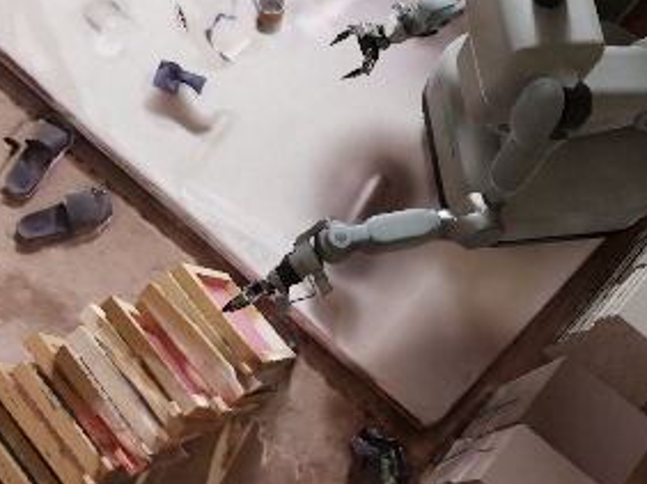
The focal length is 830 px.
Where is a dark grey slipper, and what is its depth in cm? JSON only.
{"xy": [88, 216], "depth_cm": 233.5}
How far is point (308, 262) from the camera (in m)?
1.84
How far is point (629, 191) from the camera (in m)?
2.14
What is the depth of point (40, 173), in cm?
238.7
